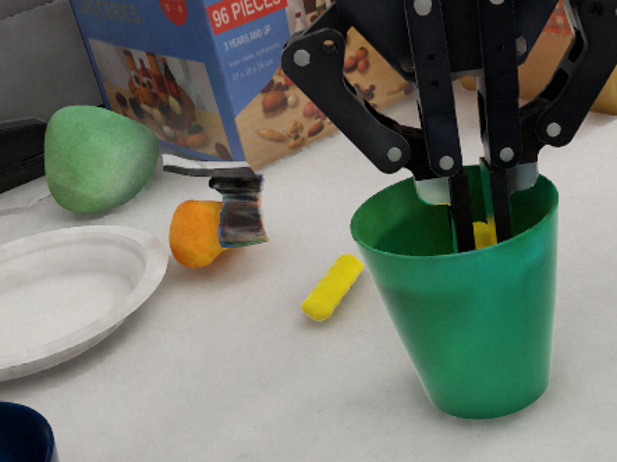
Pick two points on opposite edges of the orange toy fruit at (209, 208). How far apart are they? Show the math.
True size ≈ 4.7 cm
Edge pixels: (174, 211), (261, 205)
Apparent size = √((261 − 174)² + (211 − 205)²) = 87 px
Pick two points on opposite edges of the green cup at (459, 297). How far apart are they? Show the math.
True size ≈ 6.7 cm
Edge pixels: (381, 299), (556, 296)
Apparent size = √((556 − 381)² + (299 − 296)²) = 175 px
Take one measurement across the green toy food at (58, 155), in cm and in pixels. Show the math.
True size ≈ 6.2 cm
Edge pixels: (56, 111), (62, 207)
Apparent size = √((62 − 56)² + (207 − 111)²) = 96 px
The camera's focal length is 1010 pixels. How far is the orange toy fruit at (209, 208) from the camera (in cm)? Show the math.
Distance from the camera = focal length × true size / apparent size = 1010 × 4.7 / 87 = 54.6 cm
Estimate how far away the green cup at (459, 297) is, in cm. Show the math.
Distance from the camera = focal length × true size / apparent size = 1010 × 6.7 / 175 = 38.7 cm
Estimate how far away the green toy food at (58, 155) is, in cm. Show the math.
Distance from the camera = focal length × true size / apparent size = 1010 × 6.2 / 96 = 65.2 cm
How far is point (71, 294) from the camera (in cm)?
56.6
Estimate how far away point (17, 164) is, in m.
0.75
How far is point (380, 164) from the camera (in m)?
0.37
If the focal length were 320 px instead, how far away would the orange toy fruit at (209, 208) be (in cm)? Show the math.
Distance from the camera = focal length × true size / apparent size = 320 × 4.7 / 87 = 17.3 cm
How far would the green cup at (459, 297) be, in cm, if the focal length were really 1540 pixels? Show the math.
Distance from the camera = focal length × true size / apparent size = 1540 × 6.7 / 175 = 59.0 cm
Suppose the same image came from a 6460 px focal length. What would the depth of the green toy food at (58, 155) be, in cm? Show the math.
Distance from the camera = focal length × true size / apparent size = 6460 × 6.2 / 96 = 417.2 cm
